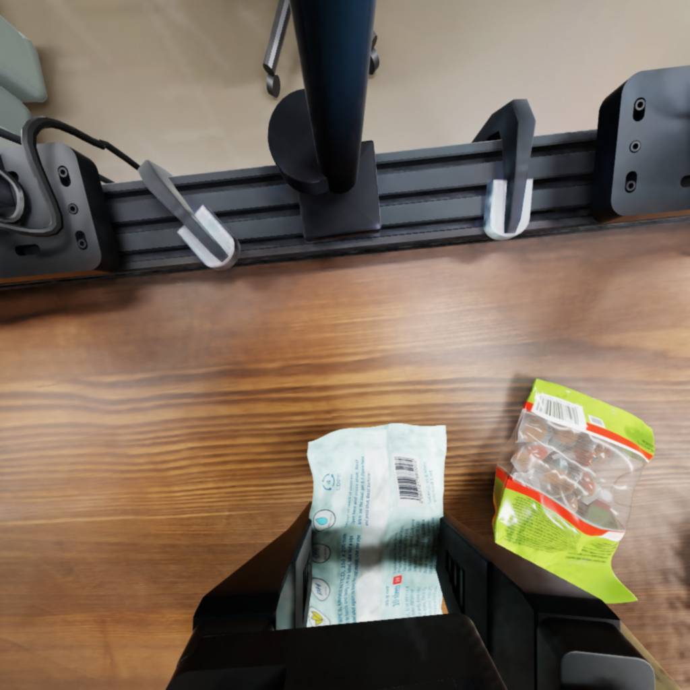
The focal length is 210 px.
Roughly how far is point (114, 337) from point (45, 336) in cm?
6.2

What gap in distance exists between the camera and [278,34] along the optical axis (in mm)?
671

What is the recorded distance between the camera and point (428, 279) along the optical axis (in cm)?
17.0

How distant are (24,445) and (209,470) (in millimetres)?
180

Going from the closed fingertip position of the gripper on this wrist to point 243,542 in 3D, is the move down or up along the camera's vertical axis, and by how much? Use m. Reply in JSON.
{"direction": "down", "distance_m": 0.100}

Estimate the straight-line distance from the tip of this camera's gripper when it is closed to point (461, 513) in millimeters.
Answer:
143

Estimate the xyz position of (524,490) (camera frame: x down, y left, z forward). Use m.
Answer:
(0.119, -0.146, 0.167)

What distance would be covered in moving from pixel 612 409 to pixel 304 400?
25.8 centimetres

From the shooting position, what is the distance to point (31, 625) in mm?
234

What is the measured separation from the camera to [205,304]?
0.576ft

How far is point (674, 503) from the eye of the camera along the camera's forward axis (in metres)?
0.199

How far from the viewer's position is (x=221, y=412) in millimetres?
191

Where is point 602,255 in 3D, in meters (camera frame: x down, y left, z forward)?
(-0.072, -0.207, 0.165)

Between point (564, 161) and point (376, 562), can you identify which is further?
point (564, 161)

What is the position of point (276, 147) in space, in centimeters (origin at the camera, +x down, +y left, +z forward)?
(-11.5, 4.0, 11.9)

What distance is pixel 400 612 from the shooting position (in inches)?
4.28

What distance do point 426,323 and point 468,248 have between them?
6.7cm

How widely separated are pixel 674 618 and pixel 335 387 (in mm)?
444

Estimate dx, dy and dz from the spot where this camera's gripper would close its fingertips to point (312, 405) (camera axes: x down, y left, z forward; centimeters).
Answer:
(-4.9, 4.5, 6.5)

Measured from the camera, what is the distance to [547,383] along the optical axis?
16.8 cm

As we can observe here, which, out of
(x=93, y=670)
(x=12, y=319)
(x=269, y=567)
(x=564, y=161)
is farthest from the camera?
(x=93, y=670)

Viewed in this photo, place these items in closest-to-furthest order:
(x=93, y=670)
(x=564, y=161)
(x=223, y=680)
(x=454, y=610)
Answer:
1. (x=223, y=680)
2. (x=454, y=610)
3. (x=564, y=161)
4. (x=93, y=670)

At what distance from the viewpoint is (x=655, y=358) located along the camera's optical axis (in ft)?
0.582

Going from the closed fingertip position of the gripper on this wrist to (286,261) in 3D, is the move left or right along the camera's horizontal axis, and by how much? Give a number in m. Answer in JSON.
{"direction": "left", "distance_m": 0.063}

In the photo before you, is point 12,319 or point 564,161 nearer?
point 564,161

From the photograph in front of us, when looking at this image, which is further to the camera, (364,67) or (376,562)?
(376,562)

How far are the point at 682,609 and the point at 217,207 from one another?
0.592 metres
